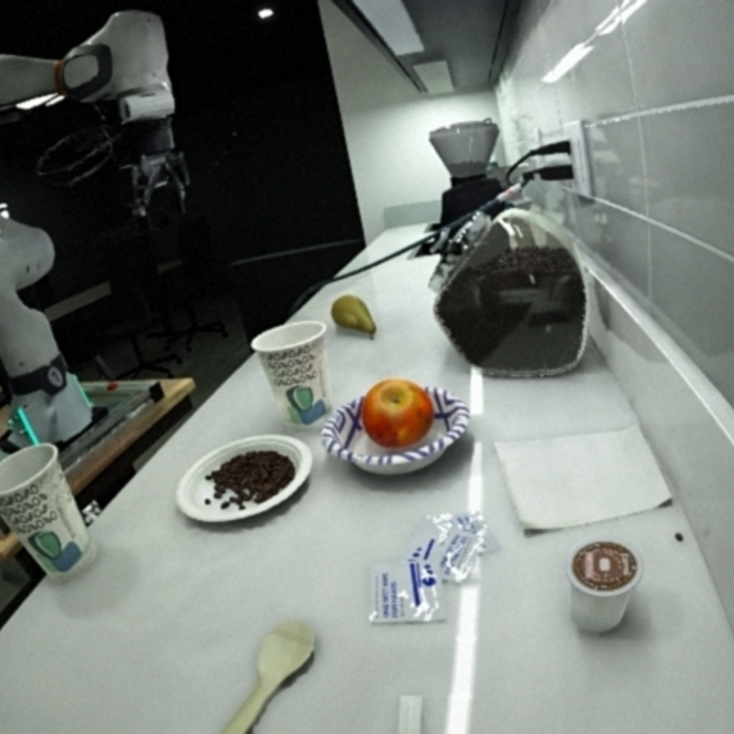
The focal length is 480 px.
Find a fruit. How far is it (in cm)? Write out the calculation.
Location: (386, 410)
Edges: (360, 414), (433, 414)
Size in pixels = 433 - 360 = 73 px
Actual size: about 7.4 cm
Depth = focal length * actual size / size in pixels = 480 * 7.4 / 73 = 48.7 cm
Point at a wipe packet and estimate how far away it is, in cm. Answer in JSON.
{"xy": [457, 557], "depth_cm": 33.9}
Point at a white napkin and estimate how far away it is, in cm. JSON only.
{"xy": [583, 465], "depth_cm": 40.7}
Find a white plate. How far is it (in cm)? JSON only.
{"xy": [193, 483], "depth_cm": 48.7}
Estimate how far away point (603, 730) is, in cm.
18.9
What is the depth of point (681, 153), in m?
0.290
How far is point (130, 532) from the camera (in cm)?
43.3
